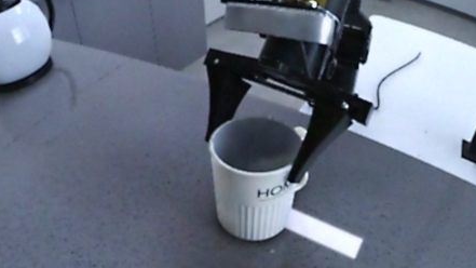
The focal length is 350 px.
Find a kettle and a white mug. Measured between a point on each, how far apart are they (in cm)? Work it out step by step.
Kettle: at (3, 36), depth ≈ 51.3 cm
White mug: at (256, 195), depth ≈ 29.4 cm
Difference across the image ≈ 49.8 cm
Depth difference = 51.3 - 29.4 = 21.9 cm
Distance = sqrt(difference across the image^2 + depth difference^2) = sqrt(49.8^2 + 21.9^2) = 54.4 cm
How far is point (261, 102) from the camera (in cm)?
51.7
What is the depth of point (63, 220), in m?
0.374
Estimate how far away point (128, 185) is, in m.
0.409
